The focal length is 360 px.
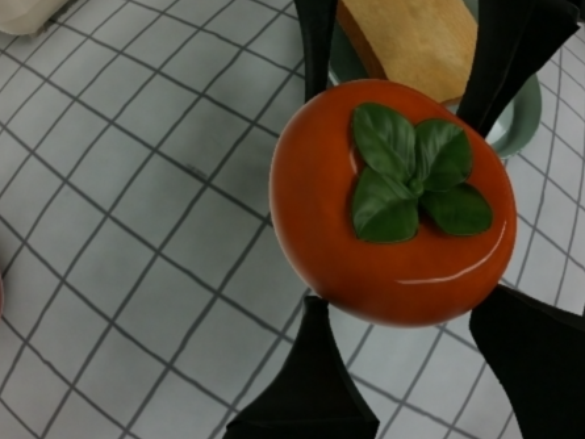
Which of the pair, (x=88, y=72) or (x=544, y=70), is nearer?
(x=88, y=72)

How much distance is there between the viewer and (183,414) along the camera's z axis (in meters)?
0.162

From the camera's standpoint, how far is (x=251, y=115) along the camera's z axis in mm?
211

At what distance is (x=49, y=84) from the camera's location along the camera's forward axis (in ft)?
0.671

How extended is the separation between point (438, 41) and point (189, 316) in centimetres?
23.1

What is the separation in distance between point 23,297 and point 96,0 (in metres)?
0.242

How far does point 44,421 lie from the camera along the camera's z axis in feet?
0.488

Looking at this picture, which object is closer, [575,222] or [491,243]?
[491,243]

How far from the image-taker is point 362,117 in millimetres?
97

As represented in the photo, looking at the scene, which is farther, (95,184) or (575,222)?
(575,222)

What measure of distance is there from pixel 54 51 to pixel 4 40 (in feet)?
0.250

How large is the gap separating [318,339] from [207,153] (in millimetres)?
147

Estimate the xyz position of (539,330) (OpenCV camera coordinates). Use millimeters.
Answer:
(72, 32, 83)

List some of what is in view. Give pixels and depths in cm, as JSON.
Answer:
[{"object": "orange persimmon", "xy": [406, 195], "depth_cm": 9.6}]

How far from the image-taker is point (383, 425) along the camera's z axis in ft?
0.556

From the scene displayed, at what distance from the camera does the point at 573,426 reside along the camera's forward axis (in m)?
0.060

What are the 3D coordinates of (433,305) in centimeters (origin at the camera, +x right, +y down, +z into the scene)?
(3.8, 2.3, 9.0)

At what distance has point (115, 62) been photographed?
213mm
